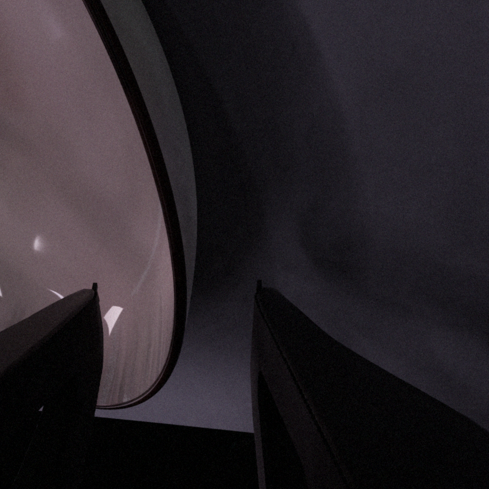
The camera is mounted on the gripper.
Input: What offset, measured in the gripper's frame, separates the fingertips from the spot at (30,85)?
Output: Reaching the spot at (30,85) means the fingers travel 3.6 cm left, 3.8 cm up and 3.9 cm forward.
Input: To aim at the spot at (251,105), where should the TCP go, across and up or down?
Output: The end effector points straight at the spot at (251,105) after shifting 1.5 cm right and 4.0 cm up.
Input: In gripper-forward terms, how far away is the spot at (251,105) from the tips?
Output: The forward distance from the fingertips along the approach axis to the spot at (251,105) is 1.2 cm.
